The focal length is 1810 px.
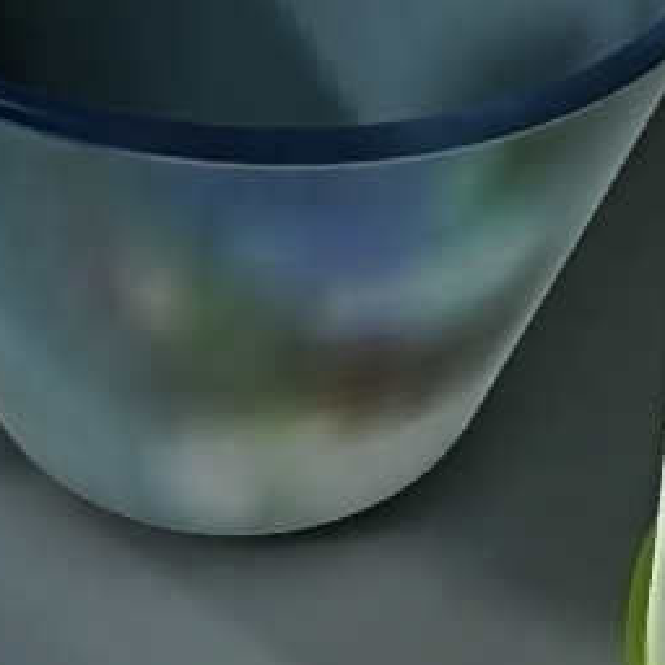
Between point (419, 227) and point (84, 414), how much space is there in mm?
46

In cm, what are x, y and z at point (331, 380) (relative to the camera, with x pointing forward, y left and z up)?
(16.0, 0.0, -0.4)

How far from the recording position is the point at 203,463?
0.17m

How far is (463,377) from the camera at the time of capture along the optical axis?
0.17 meters

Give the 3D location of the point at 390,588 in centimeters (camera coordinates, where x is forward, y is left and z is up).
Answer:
(19.1, -0.6, -2.7)

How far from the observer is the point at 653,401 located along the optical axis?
0.689 ft

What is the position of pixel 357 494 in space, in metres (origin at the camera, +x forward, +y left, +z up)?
(0.187, -0.003, -0.017)

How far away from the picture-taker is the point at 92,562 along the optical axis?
0.19 metres

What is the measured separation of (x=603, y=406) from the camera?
209 millimetres

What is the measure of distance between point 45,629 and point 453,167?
0.08 m

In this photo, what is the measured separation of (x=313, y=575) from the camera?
0.630 feet

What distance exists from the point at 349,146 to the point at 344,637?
7.4cm

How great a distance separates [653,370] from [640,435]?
0.033 feet

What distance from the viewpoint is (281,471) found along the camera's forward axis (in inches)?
6.93

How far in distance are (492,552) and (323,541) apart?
0.060 ft

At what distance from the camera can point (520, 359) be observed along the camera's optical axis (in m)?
0.21

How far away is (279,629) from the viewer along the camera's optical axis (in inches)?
7.38
